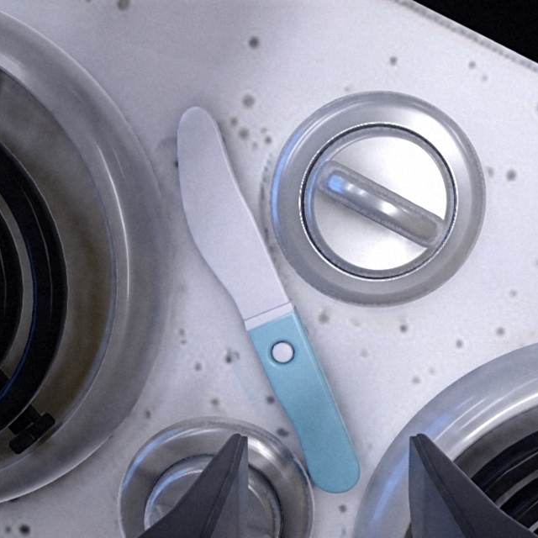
A grasp on the dial @ <357, 214> requires a jaw opening of about 3.6 centimetres.
Seen from the camera, the dial @ <357, 214> lies at a depth of 15.0 centimetres.
